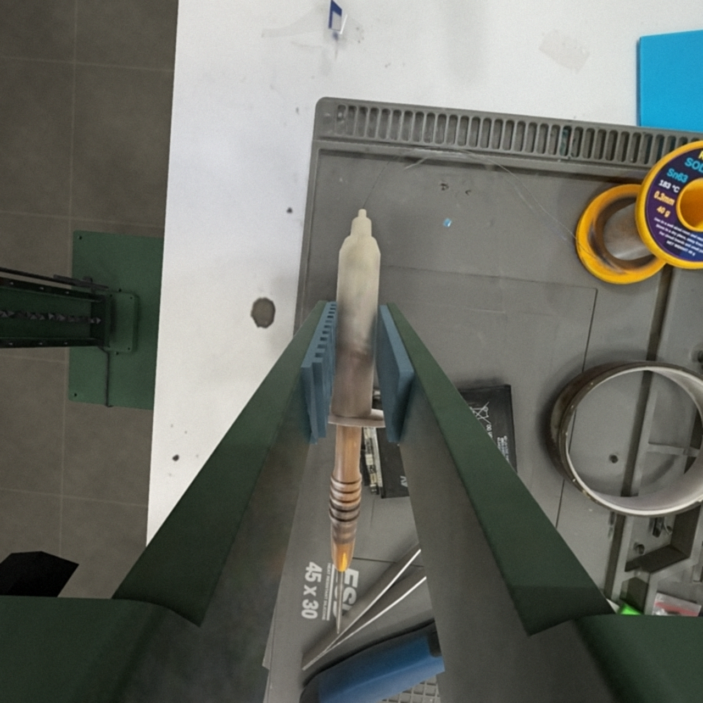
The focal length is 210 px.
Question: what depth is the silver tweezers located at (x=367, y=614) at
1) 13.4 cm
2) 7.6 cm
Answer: 1)

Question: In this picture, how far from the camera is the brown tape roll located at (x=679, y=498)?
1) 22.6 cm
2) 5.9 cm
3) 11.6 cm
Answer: 3)

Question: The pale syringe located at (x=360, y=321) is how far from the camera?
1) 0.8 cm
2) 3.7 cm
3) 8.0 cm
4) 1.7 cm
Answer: 3)

